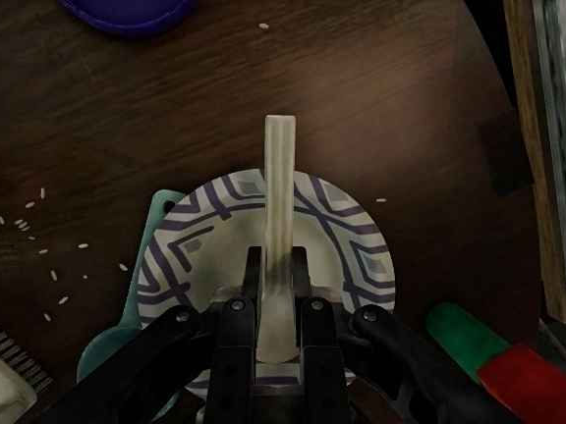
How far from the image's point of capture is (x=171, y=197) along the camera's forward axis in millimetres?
215

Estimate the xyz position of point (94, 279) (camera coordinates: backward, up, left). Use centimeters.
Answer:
(-22.9, -4.5, 12.7)

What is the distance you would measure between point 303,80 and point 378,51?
0.051m

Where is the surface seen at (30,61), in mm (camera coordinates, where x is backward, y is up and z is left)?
(-205, 92, 153)

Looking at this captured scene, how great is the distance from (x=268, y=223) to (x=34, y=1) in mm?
197

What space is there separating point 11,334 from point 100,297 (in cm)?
6.7

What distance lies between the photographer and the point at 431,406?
0.112 m

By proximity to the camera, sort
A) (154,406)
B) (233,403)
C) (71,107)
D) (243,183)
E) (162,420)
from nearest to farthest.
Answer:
(233,403)
(154,406)
(243,183)
(71,107)
(162,420)

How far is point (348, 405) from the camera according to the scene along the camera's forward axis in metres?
0.089

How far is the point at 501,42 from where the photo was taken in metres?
1.266

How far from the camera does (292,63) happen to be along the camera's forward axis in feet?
0.700

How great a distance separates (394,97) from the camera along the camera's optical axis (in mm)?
220

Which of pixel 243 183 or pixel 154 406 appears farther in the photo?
pixel 243 183

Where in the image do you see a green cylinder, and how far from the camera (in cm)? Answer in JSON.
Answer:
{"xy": [474, 343], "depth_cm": 19.8}

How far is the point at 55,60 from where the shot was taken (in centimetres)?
20.6

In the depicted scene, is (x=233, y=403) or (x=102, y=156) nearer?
(x=233, y=403)

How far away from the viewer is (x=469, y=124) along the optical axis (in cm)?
22.6

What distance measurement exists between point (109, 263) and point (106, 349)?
56 millimetres
